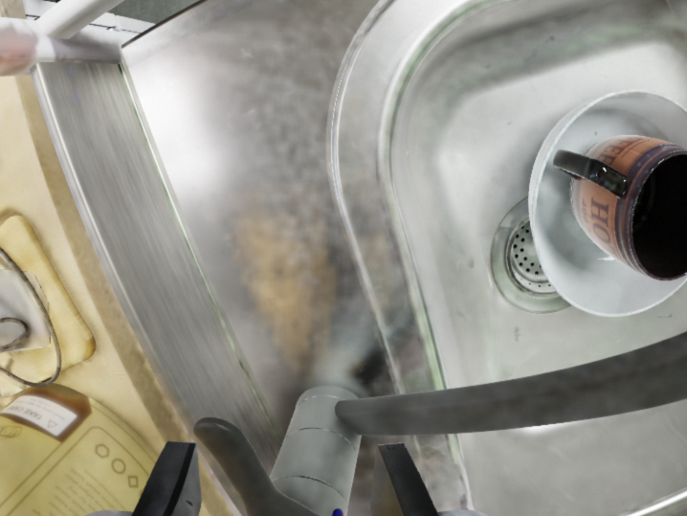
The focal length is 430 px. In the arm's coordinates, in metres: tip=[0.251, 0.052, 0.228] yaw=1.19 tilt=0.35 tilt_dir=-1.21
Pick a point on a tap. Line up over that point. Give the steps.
Tap: pixel (299, 464)
Going straight down, the gripper lands at: (351, 269)
Error right in the image ≈ -0.011 m
Error up in the image ≈ -0.079 m
Image right, in the arm's axes = (cos(yaw), sin(yaw)) = (cos(1.19), sin(1.19)) = (0.372, 0.928)
Image up, in the arm's axes = (-sin(yaw), cos(yaw)) = (-0.928, 0.372)
Move = error right × image right + error up × image up = -0.011 × (0.372, 0.928) + (-0.079) × (-0.928, 0.372) = (0.069, -0.040) m
New position = tip + move = (0.251, 0.052) + (0.069, -0.040) = (0.320, 0.012) m
Distance to move = √(0.069² + (-0.040)²) = 0.080 m
Lined up to begin with (within 0.02 m)? 0.080 ≥ 0.02, so no
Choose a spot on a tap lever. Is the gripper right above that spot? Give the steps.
Tap lever: pixel (268, 508)
Going straight down, the gripper lands at: (351, 269)
Error right in the image ≈ -0.015 m
Error up in the image ≈ -0.064 m
Image right, in the arm's axes = (cos(yaw), sin(yaw)) = (cos(1.19), sin(1.19)) = (0.372, 0.928)
Image up, in the arm's axes = (-sin(yaw), cos(yaw)) = (-0.928, 0.372)
Move = error right × image right + error up × image up = -0.015 × (0.372, 0.928) + (-0.064) × (-0.928, 0.372) = (0.054, -0.038) m
New position = tip + move = (0.251, 0.052) + (0.054, -0.038) = (0.305, 0.014) m
Distance to move = √(0.054² + (-0.038)²) = 0.066 m
Lined up (within 0.02 m)? 0.066 ≥ 0.02, so no
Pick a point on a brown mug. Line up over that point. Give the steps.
Brown mug: pixel (637, 191)
Going straight down, the gripper lands at: (351, 269)
Error right in the image ≈ 0.175 m
Error up in the image ≈ 0.050 m
Image right, in the arm's axes = (cos(yaw), sin(yaw)) = (cos(1.19), sin(1.19)) = (0.372, 0.928)
Image up, in the arm's axes = (-sin(yaw), cos(yaw)) = (-0.928, 0.372)
Move = error right × image right + error up × image up = 0.175 × (0.372, 0.928) + 0.050 × (-0.928, 0.372) = (0.019, 0.181) m
New position = tip + move = (0.251, 0.052) + (0.019, 0.181) = (0.270, 0.233) m
Distance to move = √(0.019² + 0.181²) = 0.182 m
Lined up to begin with (within 0.02 m)? 0.182 ≥ 0.02, so no
